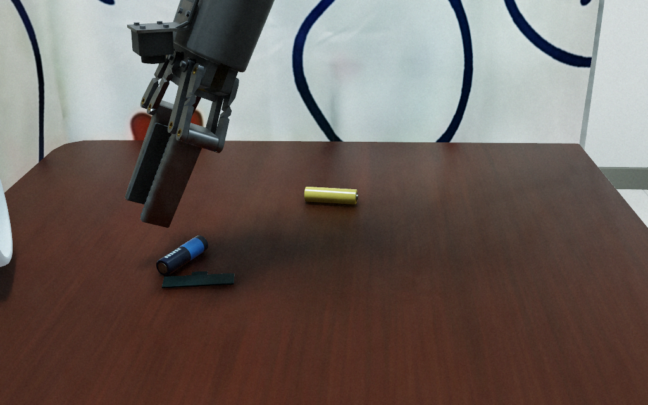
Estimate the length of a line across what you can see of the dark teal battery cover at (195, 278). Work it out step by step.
Actual size ≈ 5.3 cm
Edges: (163, 280), (234, 277)
Size in pixels = √((234 - 163)² + (280 - 277)²) = 71 px
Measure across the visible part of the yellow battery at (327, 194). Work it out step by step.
Actual size ≈ 5.0 cm
Edges: (304, 193), (358, 197)
Size in pixels = √((358 - 304)² + (197 - 193)²) = 54 px
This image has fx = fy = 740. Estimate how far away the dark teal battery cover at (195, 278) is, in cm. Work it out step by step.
Depth = focal length · actual size / size in pixels = 740 · 5.3 / 71 = 55.2 cm
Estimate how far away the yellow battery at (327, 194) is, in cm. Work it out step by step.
Depth = focal length · actual size / size in pixels = 740 · 5.0 / 54 = 68.5 cm
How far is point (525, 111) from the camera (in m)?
0.84
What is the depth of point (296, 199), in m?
0.70
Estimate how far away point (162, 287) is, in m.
0.55
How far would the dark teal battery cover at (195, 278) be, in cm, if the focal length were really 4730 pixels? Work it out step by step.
Depth = focal length · actual size / size in pixels = 4730 · 5.3 / 71 = 353.1 cm
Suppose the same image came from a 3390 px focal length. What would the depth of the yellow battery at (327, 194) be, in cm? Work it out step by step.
Depth = focal length · actual size / size in pixels = 3390 · 5.0 / 54 = 313.9 cm
